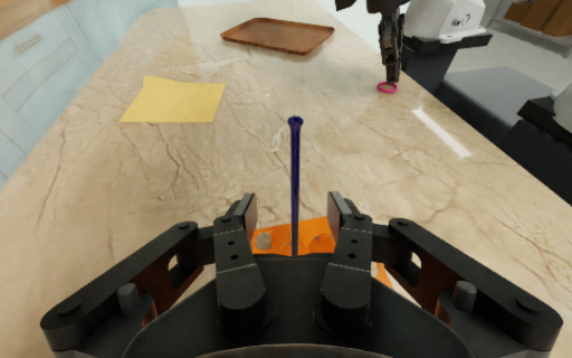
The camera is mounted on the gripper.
1. Can you tell how far the yellow cloth located at (151, 102) is from the camera?
444 millimetres.
2. Which is farther away in this picture, the brown tray located at (301, 44) or the spot at pixel (159, 279)?
The brown tray located at (301, 44).
3. The spot at pixel (442, 216) or the stirring rod located at (298, 122): which one is farther away from the camera?
The spot at pixel (442, 216).
4. depth from camera for the spot at pixel (158, 16)
864 millimetres.
5. The spot at pixel (448, 94) is less than 300 millimetres from camera, true?
No.
